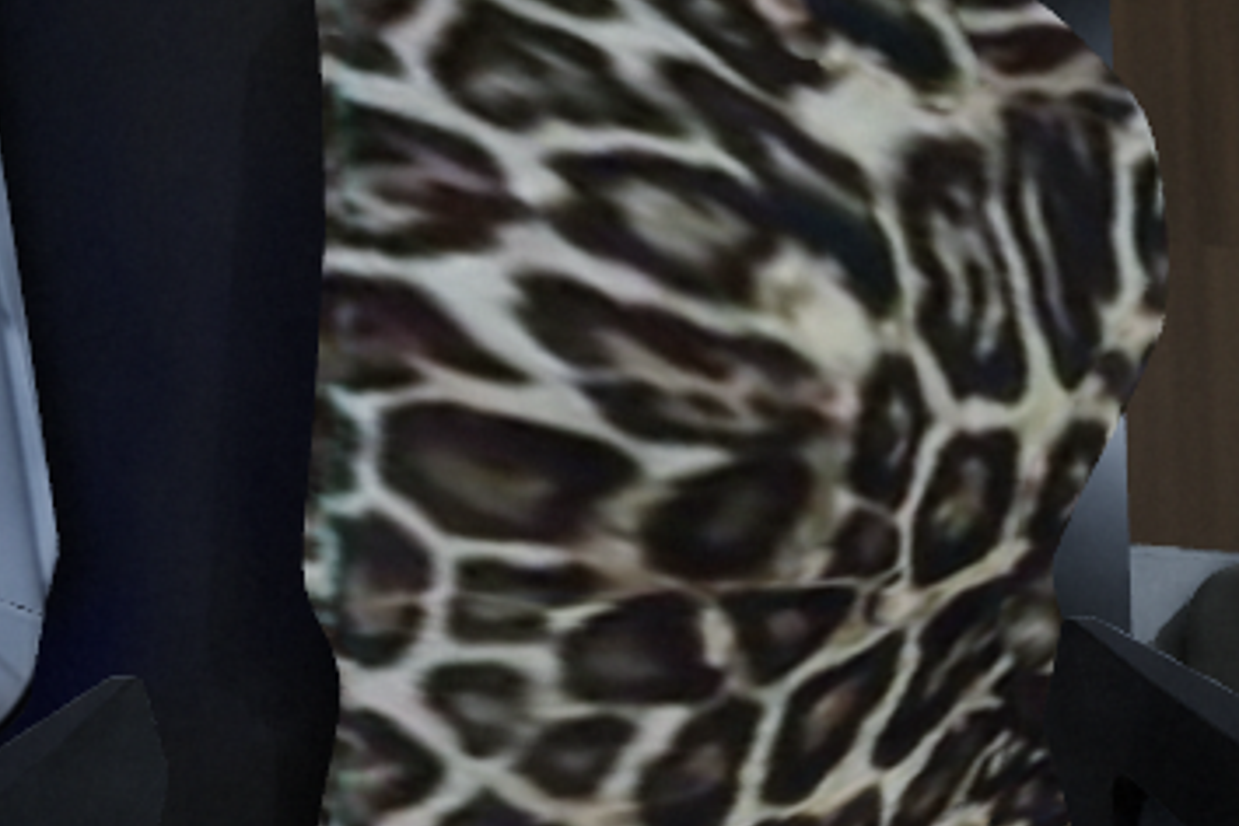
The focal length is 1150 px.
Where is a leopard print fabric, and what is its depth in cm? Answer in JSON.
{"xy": [617, 512], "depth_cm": 20.4}
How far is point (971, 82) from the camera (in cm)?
21.7
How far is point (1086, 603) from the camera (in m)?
0.261
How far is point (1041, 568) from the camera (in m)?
0.218
